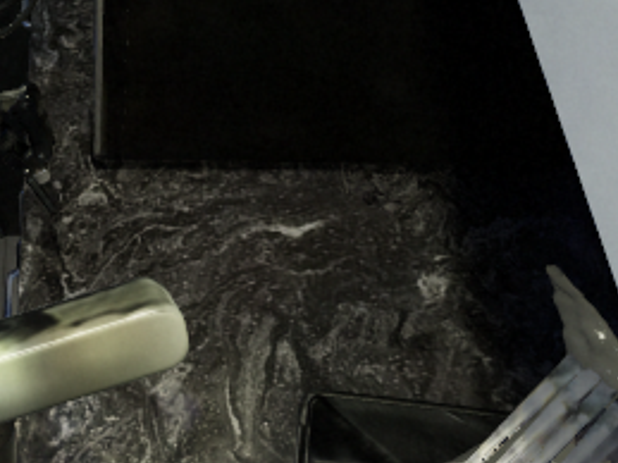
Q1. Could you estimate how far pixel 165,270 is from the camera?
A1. Around 1.143 m.

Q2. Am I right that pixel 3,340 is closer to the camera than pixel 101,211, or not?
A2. yep

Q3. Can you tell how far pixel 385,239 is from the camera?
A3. About 1.201 m from the camera.

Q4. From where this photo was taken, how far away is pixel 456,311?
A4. Its depth is about 1.154 m.

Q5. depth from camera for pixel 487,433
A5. Depth: 0.996 m.

